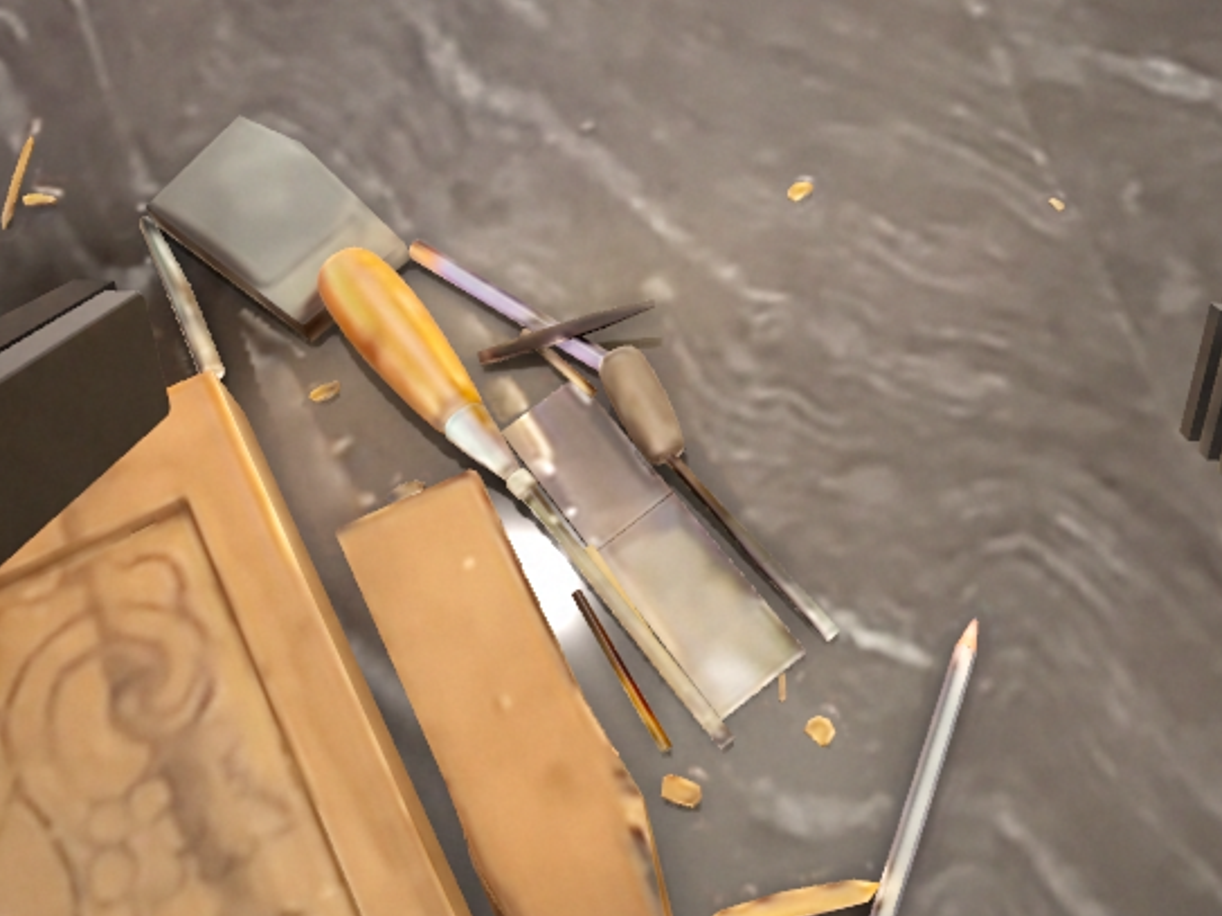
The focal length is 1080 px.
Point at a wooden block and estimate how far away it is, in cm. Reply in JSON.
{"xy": [595, 847], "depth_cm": 34.6}
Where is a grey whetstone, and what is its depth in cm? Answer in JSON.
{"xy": [246, 208], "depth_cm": 45.8}
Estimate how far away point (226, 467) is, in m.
0.384
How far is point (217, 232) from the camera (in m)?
0.453
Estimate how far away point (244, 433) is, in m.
0.400
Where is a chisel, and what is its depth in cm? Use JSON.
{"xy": [406, 363], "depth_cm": 41.1}
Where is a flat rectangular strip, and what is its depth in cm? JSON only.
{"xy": [732, 653], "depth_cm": 39.2}
